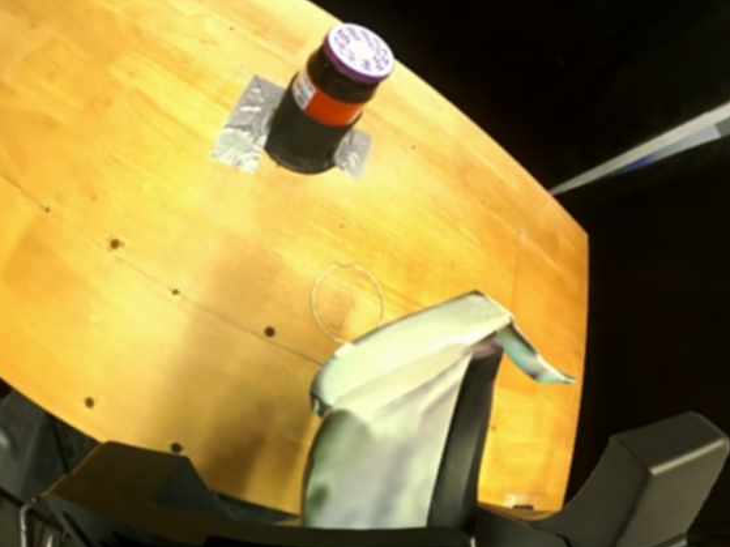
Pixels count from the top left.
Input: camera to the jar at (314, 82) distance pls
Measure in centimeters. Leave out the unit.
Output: 27.0
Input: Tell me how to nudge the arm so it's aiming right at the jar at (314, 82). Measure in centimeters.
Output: 6.8 to the left / 22.7 up
